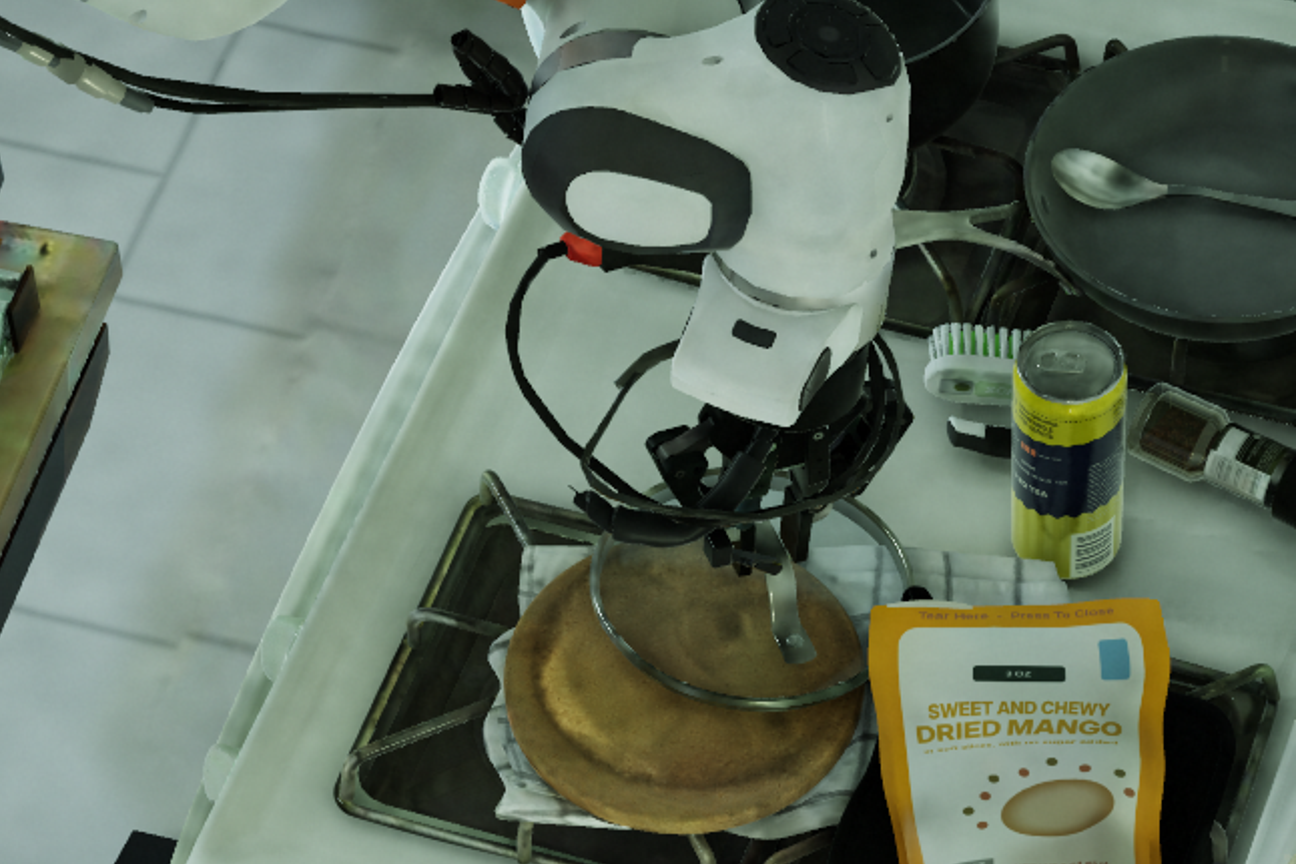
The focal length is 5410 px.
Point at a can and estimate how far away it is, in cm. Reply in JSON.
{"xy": [1060, 460], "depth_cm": 272.1}
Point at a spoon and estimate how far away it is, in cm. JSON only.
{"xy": [1096, 175], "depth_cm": 291.6}
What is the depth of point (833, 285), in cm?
253.6
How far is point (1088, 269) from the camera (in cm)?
287.3
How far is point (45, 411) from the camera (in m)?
3.176
